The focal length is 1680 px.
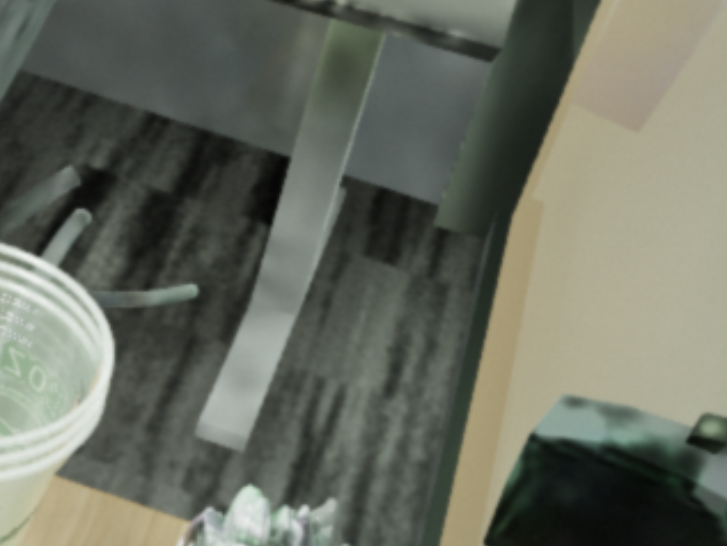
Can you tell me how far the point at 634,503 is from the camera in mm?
589

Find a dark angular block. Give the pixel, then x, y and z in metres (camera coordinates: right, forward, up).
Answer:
[599, 510], at (0.081, 0.592, -0.082)

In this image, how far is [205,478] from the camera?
2.156 m

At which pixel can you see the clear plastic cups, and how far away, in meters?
[21, 370], 0.547 meters

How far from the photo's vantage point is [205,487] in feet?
7.031

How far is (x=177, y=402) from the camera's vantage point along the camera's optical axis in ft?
7.388
